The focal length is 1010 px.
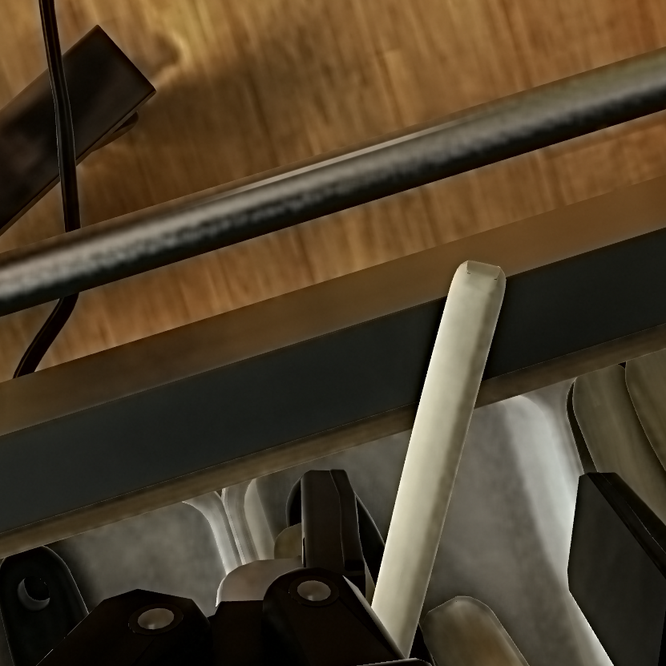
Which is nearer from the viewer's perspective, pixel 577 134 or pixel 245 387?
pixel 245 387

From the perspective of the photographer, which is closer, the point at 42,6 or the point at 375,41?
the point at 42,6

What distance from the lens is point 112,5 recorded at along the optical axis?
1.010m

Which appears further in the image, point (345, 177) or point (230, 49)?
point (230, 49)

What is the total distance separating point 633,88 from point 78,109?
0.713 m

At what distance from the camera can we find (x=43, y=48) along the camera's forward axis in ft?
3.307

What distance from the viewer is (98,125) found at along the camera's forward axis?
876mm

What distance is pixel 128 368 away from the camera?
0.257 metres

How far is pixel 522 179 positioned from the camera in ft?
3.491

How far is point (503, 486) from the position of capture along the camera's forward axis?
32.0cm

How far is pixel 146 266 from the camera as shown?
0.233 m

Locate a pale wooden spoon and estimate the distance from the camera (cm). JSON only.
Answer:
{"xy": [441, 417], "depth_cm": 19.5}

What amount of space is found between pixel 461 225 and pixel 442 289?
2.821 ft

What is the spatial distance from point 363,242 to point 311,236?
0.055 metres

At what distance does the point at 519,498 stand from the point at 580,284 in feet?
0.422

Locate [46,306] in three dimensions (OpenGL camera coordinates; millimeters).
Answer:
(-296, 27, -1032)

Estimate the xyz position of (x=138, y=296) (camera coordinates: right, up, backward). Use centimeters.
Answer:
(-20.1, 3.8, -103.9)

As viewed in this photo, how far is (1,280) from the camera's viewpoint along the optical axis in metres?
0.227
